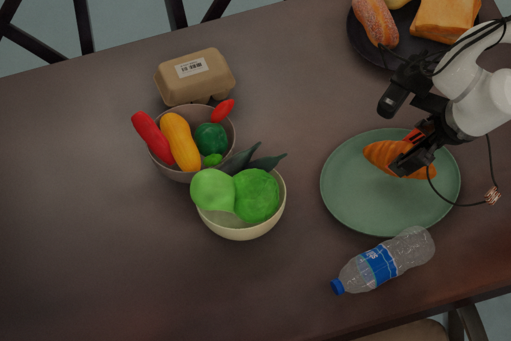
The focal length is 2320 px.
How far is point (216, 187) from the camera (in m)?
4.216
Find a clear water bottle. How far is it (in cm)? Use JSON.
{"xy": [374, 273], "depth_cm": 414.9}
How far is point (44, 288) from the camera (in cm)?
424.0
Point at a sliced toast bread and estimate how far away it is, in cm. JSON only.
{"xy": [439, 8], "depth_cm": 455.0}
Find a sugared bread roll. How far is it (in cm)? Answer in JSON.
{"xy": [371, 12], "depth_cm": 453.0}
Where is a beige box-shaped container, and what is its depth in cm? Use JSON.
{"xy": [189, 74], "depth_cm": 445.0}
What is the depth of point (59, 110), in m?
4.508
